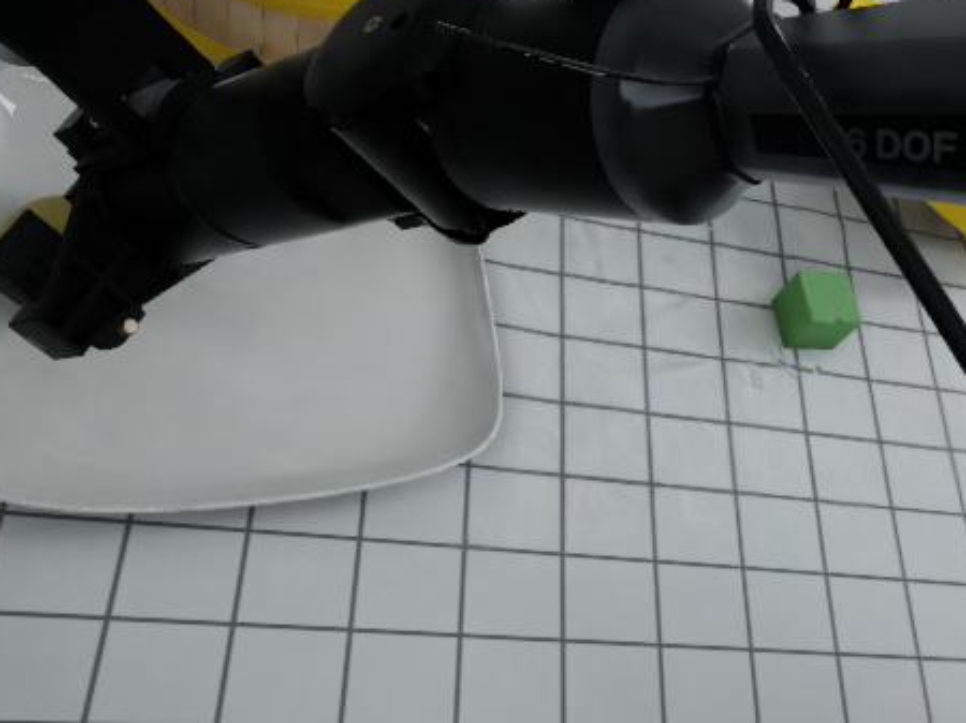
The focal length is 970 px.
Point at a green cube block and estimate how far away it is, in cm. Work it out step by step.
Position in the image: (816, 305)
Edge pixels: (777, 320), (854, 299)
Span in pixels = √((854 − 777)² + (320 − 299)²) = 80 px
Physical span ≈ 4.5 cm
Distance from the camera = focal length × physical span ÷ span in pixels = 970 × 4.5 ÷ 80 = 54.6 cm
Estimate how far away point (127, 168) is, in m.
0.329
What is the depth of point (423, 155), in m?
0.261
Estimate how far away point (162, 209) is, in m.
0.325
